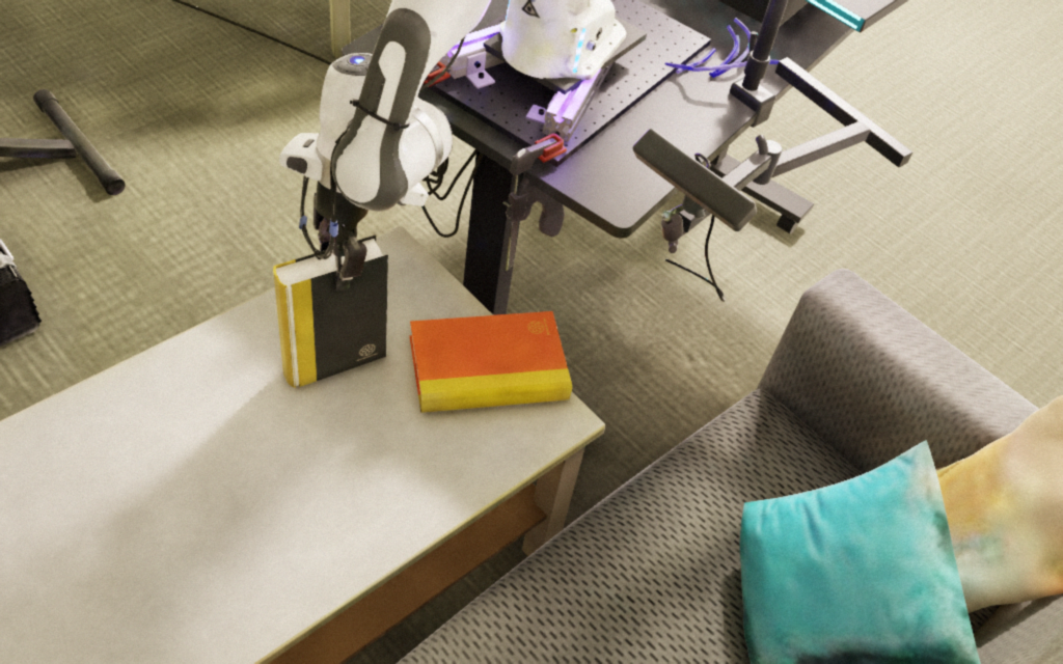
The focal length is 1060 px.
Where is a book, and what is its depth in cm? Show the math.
Location: (306, 288)
Edge pixels: (279, 328), (387, 295)
Size in the image = sqrt((387 - 279)**2 + (328 - 295)**2) = 113 px
Real size ~ 16.9 cm
Distance from the camera = focal length * real size / size in the image = 1060 * 16.9 / 113 = 158.5 cm
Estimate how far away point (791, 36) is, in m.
1.955
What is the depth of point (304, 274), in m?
1.529
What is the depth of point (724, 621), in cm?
152.6
